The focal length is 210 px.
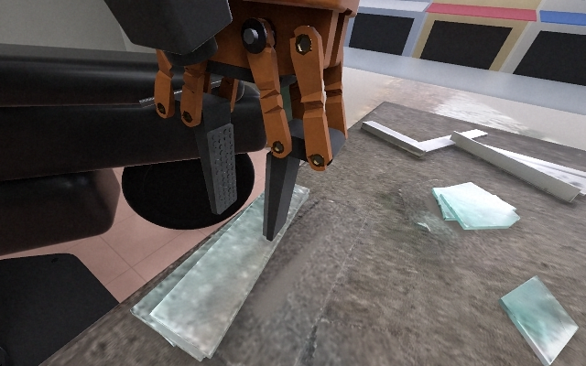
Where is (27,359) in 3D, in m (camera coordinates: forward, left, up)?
(0.351, 0.434, -0.289)

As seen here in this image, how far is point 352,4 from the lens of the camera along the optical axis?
74 mm

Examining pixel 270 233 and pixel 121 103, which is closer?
pixel 270 233

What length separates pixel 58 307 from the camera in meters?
0.413

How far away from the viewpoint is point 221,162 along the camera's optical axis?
13.6cm

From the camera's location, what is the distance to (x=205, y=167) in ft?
0.438

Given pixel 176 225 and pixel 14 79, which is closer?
pixel 14 79

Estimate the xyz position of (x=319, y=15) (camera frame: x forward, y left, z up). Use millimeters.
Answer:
(69, -8, 54)

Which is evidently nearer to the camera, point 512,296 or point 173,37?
point 173,37

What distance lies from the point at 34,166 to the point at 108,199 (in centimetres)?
22.3

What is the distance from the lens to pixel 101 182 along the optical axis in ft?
2.453

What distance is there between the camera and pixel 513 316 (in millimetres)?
150

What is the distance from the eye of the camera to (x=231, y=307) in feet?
0.400

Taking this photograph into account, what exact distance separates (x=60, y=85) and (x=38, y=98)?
0.197ft

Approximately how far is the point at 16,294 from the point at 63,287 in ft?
0.250

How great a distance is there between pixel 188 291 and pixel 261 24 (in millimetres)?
139

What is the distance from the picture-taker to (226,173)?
0.145 metres
